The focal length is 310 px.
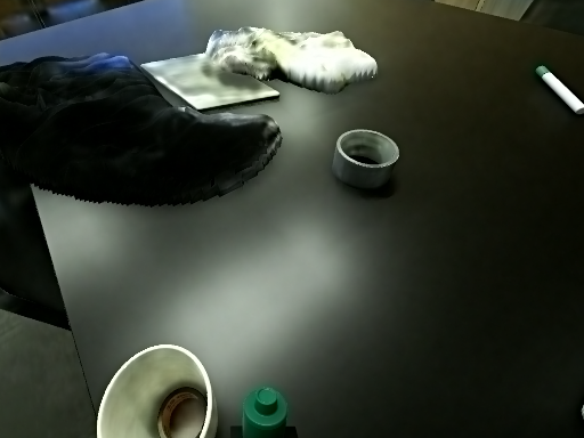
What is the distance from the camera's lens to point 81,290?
37.4 cm

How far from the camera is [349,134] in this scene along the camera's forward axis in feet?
1.668

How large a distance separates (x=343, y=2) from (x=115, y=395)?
3.954 ft

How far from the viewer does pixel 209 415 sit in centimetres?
22.4

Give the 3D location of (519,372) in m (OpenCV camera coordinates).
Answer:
(0.215, 0.147, 0.373)

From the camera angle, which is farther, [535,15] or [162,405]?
[535,15]

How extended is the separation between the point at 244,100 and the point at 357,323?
0.478 meters

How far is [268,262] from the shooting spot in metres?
0.421

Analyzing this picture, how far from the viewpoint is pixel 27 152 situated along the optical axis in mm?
456

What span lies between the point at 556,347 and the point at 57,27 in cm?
145.1

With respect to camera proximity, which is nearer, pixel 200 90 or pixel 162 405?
pixel 162 405

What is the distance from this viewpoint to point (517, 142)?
59.5 centimetres

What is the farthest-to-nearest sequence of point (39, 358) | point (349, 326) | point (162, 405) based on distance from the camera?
point (39, 358) > point (349, 326) > point (162, 405)

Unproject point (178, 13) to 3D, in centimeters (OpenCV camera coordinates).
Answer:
(-41.1, -73.5, 97.6)

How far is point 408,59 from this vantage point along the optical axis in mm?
772

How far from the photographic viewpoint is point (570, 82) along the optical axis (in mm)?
718

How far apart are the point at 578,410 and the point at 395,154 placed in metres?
0.315
